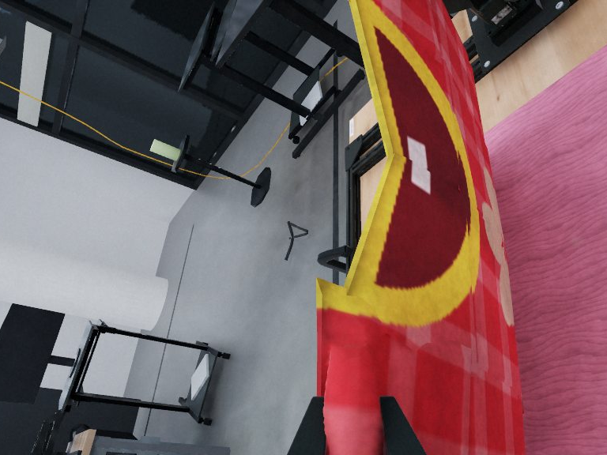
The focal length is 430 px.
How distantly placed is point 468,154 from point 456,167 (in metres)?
0.028

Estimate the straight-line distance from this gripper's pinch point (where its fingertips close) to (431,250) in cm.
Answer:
8.3

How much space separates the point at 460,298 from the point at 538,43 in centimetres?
51.3

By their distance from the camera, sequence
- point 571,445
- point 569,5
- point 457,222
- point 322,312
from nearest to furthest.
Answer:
point 322,312 < point 457,222 < point 571,445 < point 569,5

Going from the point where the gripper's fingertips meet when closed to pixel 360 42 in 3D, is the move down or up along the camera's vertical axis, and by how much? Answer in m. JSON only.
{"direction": "up", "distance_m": 0.129}

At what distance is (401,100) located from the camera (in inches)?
7.61

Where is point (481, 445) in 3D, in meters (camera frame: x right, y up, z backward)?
(0.067, -0.081, -0.155)

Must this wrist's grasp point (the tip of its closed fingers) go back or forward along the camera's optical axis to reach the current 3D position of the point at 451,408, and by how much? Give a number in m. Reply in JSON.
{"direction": "forward", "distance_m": 0.038}

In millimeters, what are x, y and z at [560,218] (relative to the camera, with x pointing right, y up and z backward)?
(205, 7, -326)

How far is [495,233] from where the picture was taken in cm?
23.8

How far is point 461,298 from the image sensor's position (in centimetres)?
17.0

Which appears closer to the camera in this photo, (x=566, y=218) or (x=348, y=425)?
(x=348, y=425)

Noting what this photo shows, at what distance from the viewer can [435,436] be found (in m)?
0.135

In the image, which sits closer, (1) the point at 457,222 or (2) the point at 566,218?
(1) the point at 457,222

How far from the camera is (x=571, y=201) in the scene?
322 mm

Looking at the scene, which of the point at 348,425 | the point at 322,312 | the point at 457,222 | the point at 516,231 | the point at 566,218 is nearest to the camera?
the point at 348,425

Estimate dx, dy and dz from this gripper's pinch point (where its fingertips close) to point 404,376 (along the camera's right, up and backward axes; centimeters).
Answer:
(1.9, -0.1, -2.5)

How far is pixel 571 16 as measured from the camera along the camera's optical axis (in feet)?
1.646

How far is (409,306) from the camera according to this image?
14.6cm

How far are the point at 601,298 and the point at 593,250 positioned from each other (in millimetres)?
35

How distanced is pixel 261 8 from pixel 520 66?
1326mm

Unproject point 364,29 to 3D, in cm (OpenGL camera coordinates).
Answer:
(2.9, 9.0, -19.3)

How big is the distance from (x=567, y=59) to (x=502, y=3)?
0.344 ft

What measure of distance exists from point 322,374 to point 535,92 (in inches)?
21.05

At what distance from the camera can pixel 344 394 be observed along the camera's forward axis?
0.304 ft

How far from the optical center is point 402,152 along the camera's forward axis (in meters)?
0.181

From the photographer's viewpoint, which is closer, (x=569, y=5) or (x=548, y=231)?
(x=548, y=231)
